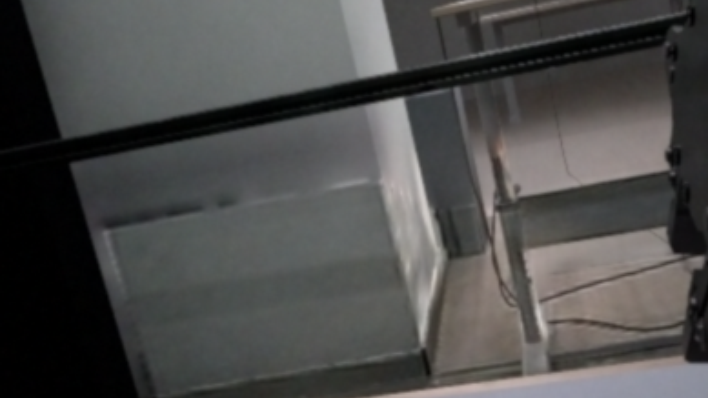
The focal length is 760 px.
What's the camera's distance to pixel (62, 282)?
4.6 feet
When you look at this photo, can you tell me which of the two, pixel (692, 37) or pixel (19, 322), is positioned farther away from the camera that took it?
pixel (19, 322)
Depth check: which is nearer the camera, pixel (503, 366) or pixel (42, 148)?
pixel (42, 148)
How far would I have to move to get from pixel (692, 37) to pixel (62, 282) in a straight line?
4.5 feet
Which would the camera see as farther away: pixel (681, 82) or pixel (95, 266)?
pixel (95, 266)
